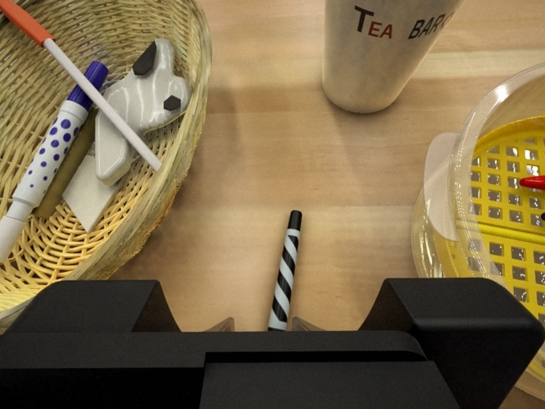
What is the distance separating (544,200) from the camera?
178 mm

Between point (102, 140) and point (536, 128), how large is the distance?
273 millimetres

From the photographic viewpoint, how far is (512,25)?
256 millimetres

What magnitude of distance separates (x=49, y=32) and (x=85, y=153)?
0.300 feet

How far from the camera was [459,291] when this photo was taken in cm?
4.9

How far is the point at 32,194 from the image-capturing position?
0.171 meters

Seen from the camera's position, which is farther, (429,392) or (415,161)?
(415,161)

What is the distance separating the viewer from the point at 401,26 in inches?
5.93

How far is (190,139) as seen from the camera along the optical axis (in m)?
0.149

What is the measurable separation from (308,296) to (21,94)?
0.245 m

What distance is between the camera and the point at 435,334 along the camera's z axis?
0.044 meters

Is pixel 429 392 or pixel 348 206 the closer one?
pixel 429 392

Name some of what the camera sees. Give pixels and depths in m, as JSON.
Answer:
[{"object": "polka dot marker", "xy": [52, 144], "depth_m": 0.180}, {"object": "white stick", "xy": [48, 42], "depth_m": 0.185}, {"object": "striped marker", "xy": [278, 302], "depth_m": 0.169}]

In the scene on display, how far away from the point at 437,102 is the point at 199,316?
226 millimetres

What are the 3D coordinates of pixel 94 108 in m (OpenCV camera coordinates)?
(-0.127, -0.068, 0.206)

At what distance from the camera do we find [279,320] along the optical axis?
0.165m

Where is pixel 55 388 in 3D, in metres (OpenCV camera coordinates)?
(-0.028, 0.023, 0.036)

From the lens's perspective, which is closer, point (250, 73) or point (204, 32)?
point (204, 32)
